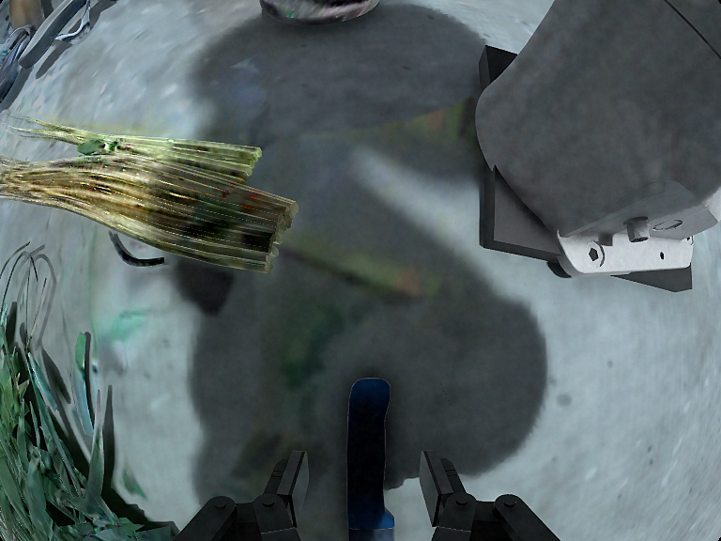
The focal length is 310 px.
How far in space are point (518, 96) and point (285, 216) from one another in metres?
0.143

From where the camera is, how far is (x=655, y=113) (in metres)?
0.068

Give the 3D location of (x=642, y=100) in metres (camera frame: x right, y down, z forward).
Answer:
(0.108, -0.065, 0.070)

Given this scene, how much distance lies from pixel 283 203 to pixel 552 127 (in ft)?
0.478

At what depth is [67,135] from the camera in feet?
0.640

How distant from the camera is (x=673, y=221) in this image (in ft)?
0.392

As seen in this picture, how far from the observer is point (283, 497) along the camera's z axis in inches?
3.91

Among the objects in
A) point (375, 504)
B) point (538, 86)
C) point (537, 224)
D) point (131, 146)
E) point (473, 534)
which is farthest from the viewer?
point (131, 146)

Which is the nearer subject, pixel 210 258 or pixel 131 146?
pixel 210 258

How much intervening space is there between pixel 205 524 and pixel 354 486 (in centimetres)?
8.6

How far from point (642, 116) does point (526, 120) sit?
0.066 metres

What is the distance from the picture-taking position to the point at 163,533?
0.129 meters

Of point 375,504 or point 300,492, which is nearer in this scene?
point 300,492

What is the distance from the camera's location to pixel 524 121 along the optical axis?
13.4 cm

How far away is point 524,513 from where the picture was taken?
78 mm

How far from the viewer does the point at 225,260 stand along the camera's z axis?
0.525 ft

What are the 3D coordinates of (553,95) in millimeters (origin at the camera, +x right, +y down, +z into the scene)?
(90, -81, 108)
